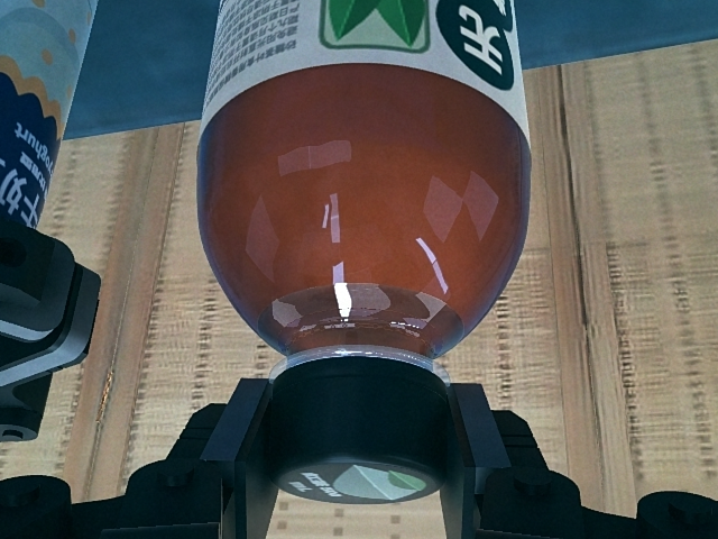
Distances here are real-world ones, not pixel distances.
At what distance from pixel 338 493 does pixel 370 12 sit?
83 mm

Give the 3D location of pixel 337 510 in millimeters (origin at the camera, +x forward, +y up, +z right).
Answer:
(825, -238, -22)

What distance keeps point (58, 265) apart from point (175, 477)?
85 mm

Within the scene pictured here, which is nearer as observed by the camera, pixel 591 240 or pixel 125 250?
pixel 591 240

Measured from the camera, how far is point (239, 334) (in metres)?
0.927

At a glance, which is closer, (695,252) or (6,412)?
(6,412)

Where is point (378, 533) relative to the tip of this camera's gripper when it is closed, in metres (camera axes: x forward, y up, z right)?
(0.662, -0.226, 0.019)

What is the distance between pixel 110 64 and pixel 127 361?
0.628 metres

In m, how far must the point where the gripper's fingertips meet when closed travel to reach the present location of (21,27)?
0.128

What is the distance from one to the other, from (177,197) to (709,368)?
63.7cm

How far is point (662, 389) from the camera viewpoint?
838 mm

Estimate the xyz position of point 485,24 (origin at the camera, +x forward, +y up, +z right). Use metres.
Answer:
(0.155, 0.046, 0.023)

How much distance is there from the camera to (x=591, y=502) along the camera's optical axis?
0.786 metres

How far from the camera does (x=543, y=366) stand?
87.4 cm

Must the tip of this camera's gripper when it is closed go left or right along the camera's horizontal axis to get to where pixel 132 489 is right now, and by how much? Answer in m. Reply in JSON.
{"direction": "left", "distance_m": 0.029}

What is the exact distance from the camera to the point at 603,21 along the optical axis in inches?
12.01

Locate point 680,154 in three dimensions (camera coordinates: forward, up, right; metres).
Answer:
(0.962, 0.133, 0.371)

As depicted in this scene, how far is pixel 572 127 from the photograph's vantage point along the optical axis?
1003 millimetres

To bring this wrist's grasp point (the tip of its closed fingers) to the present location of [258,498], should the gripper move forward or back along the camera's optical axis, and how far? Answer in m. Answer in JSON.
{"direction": "back", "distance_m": 0.019}

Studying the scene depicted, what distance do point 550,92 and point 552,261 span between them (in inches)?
9.49

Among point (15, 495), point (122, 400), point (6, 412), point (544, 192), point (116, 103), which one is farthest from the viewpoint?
point (544, 192)

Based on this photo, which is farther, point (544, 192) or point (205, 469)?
point (544, 192)

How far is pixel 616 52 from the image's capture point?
31.8 centimetres

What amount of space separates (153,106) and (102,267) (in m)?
0.667

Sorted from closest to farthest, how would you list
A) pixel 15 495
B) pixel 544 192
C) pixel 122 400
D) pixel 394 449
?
pixel 15 495 → pixel 394 449 → pixel 122 400 → pixel 544 192

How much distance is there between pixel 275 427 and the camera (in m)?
0.137

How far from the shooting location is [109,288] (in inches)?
37.85
